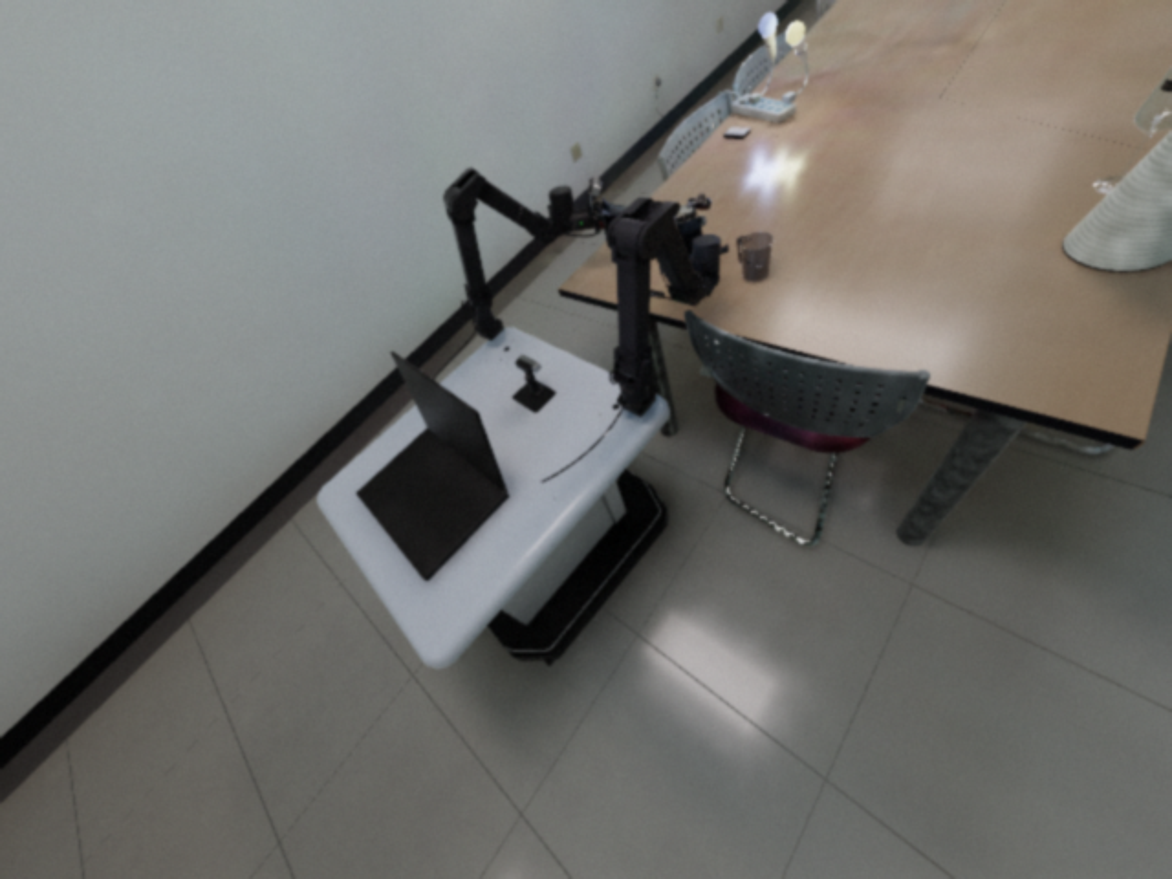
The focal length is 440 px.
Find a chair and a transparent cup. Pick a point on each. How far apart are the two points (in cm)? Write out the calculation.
Chair: pixel (788, 390), depth ≈ 101.6 cm
Transparent cup: pixel (755, 259), depth ≈ 109.9 cm
Offset in the image plane ≈ 34.4 cm
Depth offset = 109.9 − 101.6 = 8.3 cm
Total distance = √(offset in the image plane² + depth offset²) = √(34.4² + 8.3²) = 35.4 cm
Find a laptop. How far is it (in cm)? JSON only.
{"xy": [451, 489], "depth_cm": 107.7}
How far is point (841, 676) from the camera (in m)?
1.236
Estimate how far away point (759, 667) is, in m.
1.305
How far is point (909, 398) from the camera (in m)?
0.862
